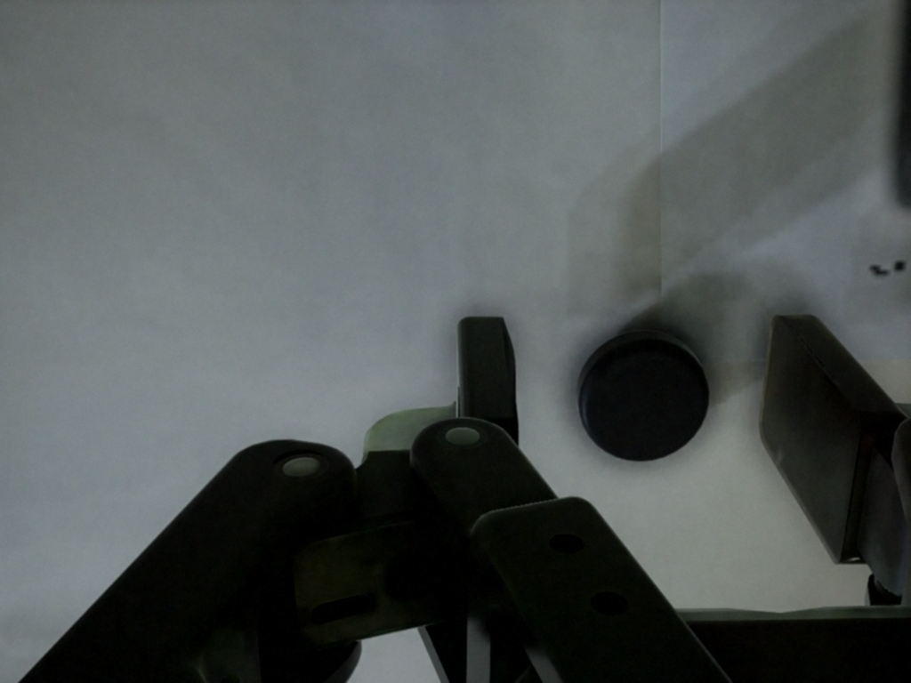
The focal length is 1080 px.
> How far ahead of the fingertips, in the direction they point, is the surface at (673, 11)?
About 0.9 cm
> Sideways move to line up with the surface at (15, 519), please.
10.5 cm to the left
> Say the move that gets the fingers lined up with the surface at (587, 463).
0.5 cm to the left, 2.2 cm down
> Which way should you move, and how far in each direction, so you point directly at the surface at (673, 11)?
0.4 cm to the right, 5.3 cm up
> Determine the axial distance between the fingertips and the surface at (15, 519).
About 0.9 cm
> Based on the wrist camera, what up or down move of the end effector aligns it with the surface at (15, 519)?
3.2 cm down
